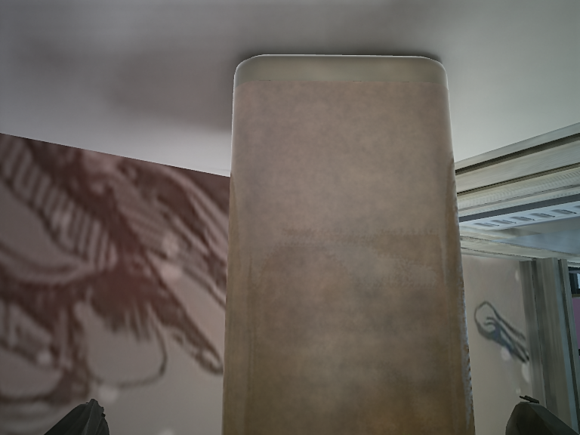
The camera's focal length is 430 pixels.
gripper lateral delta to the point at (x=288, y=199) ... left by 0.004m
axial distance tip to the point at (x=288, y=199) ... 0.011m
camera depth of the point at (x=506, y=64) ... 0.094m
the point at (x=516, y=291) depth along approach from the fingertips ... 0.257m
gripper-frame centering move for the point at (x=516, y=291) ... right by 0.210m; down by 0.167m
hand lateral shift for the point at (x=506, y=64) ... right by 0.044m
